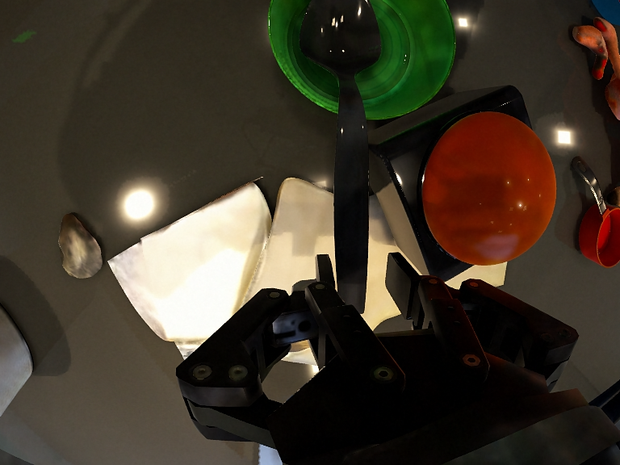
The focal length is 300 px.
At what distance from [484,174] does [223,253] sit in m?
0.195

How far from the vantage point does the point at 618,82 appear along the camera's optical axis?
0.170m

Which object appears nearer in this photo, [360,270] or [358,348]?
[358,348]

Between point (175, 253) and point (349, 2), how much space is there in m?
0.237

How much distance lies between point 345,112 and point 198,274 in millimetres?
174

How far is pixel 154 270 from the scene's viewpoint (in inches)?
9.51

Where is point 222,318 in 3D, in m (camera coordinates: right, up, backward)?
(-0.079, -0.078, -0.260)

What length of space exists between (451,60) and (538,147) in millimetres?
81

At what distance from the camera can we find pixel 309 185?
0.743 feet

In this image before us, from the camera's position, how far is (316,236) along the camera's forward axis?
0.241 meters

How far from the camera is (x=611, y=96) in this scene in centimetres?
18.3

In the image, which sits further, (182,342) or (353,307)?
(182,342)

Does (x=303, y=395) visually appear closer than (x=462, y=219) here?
Yes

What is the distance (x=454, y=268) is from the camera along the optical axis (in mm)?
170

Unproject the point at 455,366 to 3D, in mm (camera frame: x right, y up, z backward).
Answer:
(38, -35, -68)

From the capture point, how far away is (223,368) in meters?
0.075

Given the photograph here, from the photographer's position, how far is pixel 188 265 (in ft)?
0.791

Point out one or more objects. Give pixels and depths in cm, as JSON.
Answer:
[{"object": "black utensil", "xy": [354, 50], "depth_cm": 18.9}, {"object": "orange dome", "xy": [445, 171], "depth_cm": 13.3}, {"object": "napkin", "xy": [174, 284], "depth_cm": 24.7}, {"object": "red measuring cup", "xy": [607, 254], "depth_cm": 25.3}]
